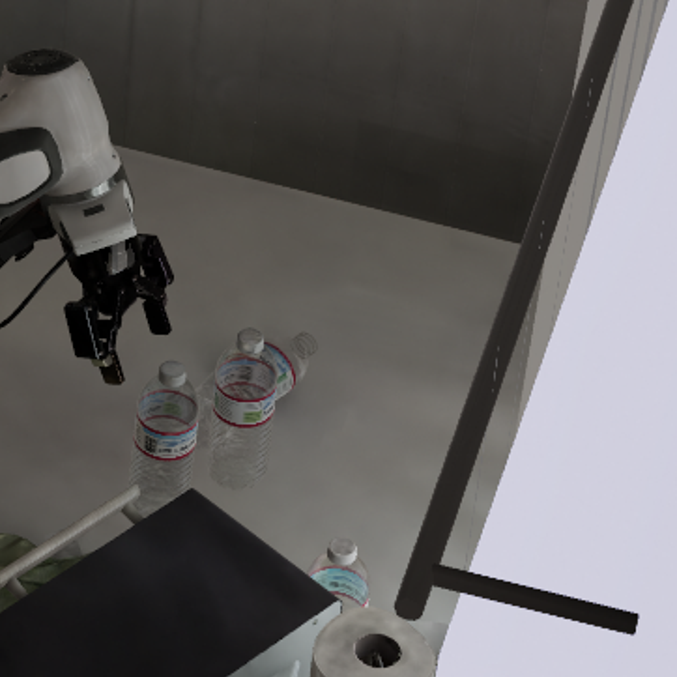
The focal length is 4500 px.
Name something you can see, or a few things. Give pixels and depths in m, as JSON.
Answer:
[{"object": "mini oven", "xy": [186, 664], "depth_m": 4.204}]

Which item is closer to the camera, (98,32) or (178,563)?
(178,563)

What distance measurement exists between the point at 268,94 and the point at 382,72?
0.158 meters

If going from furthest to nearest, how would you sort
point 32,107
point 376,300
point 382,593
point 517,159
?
1. point 517,159
2. point 376,300
3. point 382,593
4. point 32,107

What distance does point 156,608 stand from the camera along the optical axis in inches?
167.47

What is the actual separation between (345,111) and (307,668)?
1366 mm

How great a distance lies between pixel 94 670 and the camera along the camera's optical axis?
13.738ft

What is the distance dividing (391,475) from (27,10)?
110.8 cm

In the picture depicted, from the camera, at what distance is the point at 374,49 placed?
5470 mm

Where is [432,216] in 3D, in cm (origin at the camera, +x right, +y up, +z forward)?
(11.8, 15.3, 561.8)

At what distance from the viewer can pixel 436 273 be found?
4959 mm

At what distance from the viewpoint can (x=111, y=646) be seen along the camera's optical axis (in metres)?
4.212

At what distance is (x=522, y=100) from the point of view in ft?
17.922

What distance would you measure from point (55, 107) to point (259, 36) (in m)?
1.223

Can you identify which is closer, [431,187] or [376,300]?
[376,300]

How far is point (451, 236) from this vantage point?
500.8 centimetres

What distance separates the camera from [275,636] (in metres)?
4.242

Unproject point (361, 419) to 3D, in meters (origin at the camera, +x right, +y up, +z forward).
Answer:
(0.025, -0.086, 4.774)
